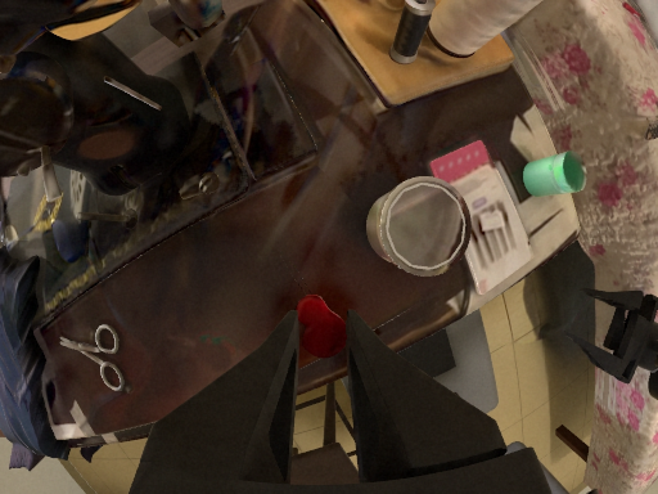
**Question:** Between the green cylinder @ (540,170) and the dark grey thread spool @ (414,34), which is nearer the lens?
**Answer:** the dark grey thread spool

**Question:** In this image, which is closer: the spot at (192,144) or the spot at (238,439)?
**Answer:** the spot at (238,439)

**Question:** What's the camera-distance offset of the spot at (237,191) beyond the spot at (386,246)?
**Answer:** 3.7 centimeters

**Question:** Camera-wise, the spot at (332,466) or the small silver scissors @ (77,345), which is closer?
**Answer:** the small silver scissors @ (77,345)

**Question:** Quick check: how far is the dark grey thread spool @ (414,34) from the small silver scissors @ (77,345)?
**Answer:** 35.1 centimeters

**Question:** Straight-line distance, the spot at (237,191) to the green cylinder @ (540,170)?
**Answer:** 21.9 centimeters

